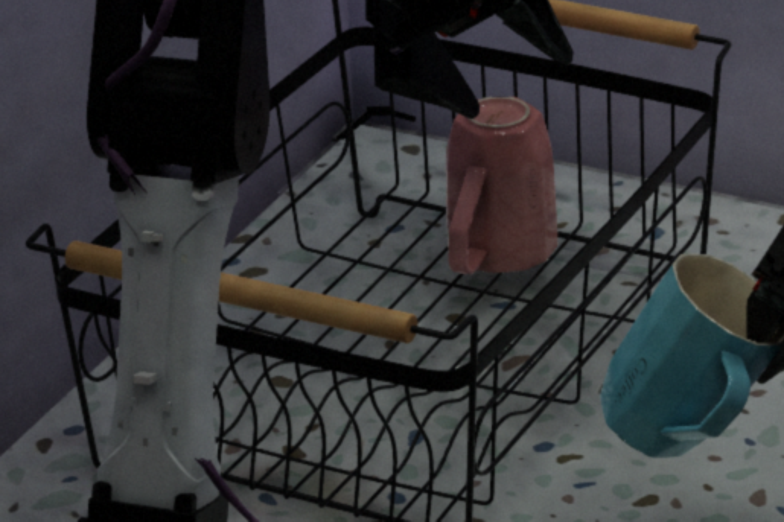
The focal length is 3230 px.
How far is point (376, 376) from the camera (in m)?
2.022
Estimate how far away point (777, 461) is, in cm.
218.8
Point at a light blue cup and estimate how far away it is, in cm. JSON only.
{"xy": [684, 373], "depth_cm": 194.2}
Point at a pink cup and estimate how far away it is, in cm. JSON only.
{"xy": [510, 183], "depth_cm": 233.4}
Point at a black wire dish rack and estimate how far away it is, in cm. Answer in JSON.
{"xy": [390, 329], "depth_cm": 197.6}
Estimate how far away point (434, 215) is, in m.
2.502
